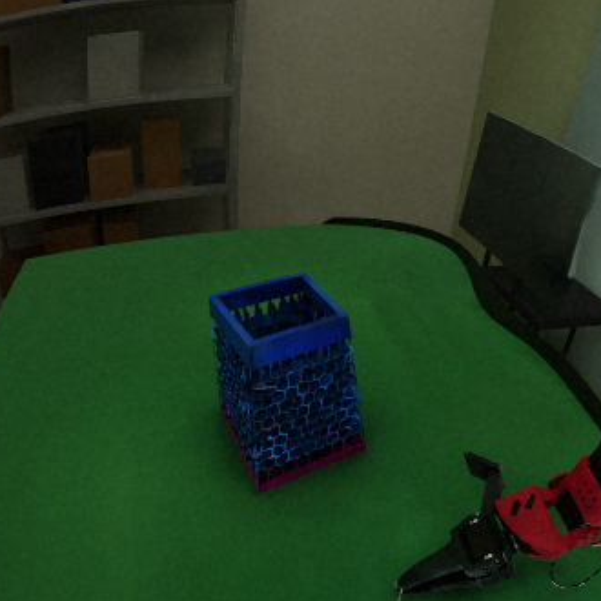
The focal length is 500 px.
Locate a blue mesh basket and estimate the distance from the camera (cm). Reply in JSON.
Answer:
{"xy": [268, 365], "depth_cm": 41.7}

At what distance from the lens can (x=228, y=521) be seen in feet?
1.437

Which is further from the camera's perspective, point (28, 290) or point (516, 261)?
point (516, 261)

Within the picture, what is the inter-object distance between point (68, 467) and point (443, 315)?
587 millimetres

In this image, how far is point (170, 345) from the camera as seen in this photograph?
696 millimetres

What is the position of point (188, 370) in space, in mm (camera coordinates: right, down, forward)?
(-148, 87, 645)

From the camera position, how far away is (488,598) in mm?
357

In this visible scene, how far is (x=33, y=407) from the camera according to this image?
0.579 meters

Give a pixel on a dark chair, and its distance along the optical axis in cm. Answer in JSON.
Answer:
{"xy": [552, 184], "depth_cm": 143.4}

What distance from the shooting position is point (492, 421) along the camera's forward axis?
0.564 meters

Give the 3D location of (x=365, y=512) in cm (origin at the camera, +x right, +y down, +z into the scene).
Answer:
(5.9, 20.3, 44.7)

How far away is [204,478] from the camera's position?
486 millimetres

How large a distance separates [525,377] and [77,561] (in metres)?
0.593

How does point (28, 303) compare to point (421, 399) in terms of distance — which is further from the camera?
point (28, 303)

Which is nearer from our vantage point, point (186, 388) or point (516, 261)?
point (186, 388)

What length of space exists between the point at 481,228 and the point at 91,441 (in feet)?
5.537

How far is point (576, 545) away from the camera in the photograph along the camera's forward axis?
319 millimetres

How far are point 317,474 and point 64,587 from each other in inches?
10.95

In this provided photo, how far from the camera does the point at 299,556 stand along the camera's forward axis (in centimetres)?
40.4
